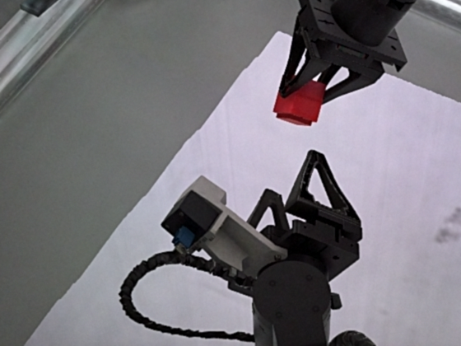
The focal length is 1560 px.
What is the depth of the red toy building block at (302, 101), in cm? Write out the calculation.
Physical span ~ 4.2 cm
Edges: (277, 95), (320, 106)
Apparent span = sqrt((320 - 277)**2 + (106 - 95)**2) = 44 px
Depth = focal length * physical span / apparent span = 1560 * 4.2 / 44 = 148.9 cm
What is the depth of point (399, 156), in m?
1.599
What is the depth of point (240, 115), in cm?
163.5
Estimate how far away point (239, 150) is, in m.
1.603
